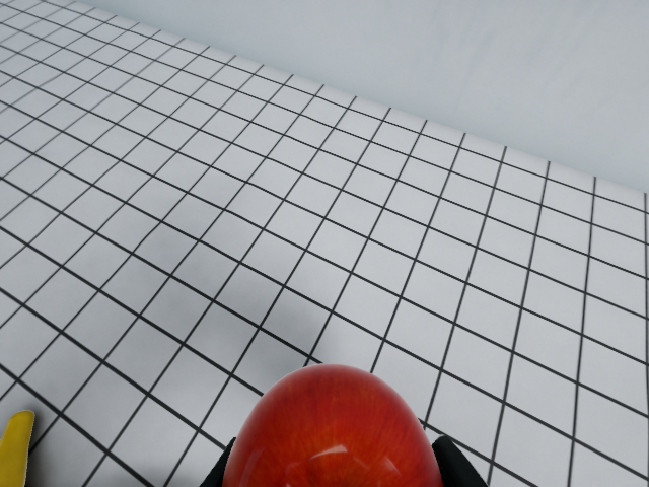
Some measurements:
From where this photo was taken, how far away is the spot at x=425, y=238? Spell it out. two hundred forty-seven millimetres
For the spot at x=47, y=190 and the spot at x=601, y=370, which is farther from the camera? the spot at x=47, y=190
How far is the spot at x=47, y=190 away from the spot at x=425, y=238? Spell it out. three hundred ninety-nine millimetres
